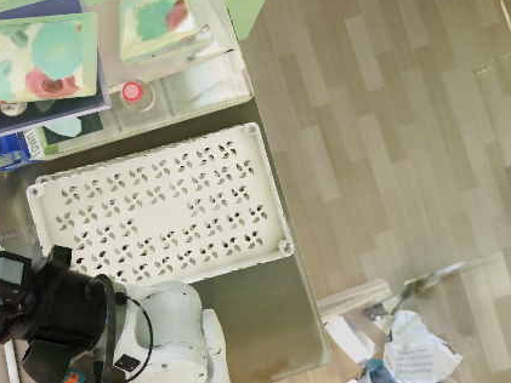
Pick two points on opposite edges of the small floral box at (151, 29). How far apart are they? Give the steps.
True span ~ 9.4 cm
Opposite edges: (119, 32), (196, 25)
Apparent span = sqrt((196 - 119)**2 + (32 - 25)**2) = 77 px
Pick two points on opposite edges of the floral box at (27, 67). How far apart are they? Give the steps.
True span ~ 9.5 cm
Opposite edges: (23, 18), (30, 101)
Apparent span = sqrt((30 - 23)**2 + (101 - 18)**2) = 83 px
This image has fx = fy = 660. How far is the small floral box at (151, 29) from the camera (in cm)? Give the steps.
Distance from the camera = focal length * true span / apparent span = 660 * 9.4 / 77 = 80.6 cm
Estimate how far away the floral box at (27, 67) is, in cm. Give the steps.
Distance from the camera = focal length * true span / apparent span = 660 * 9.5 / 83 = 75.5 cm
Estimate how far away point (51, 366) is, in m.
0.591
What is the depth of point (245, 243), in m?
1.005
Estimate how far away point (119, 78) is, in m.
0.864
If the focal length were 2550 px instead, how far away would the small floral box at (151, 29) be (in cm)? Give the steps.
Distance from the camera = focal length * true span / apparent span = 2550 * 9.4 / 77 = 311.3 cm
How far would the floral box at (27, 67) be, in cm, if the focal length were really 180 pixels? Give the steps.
Distance from the camera = focal length * true span / apparent span = 180 * 9.5 / 83 = 20.6 cm
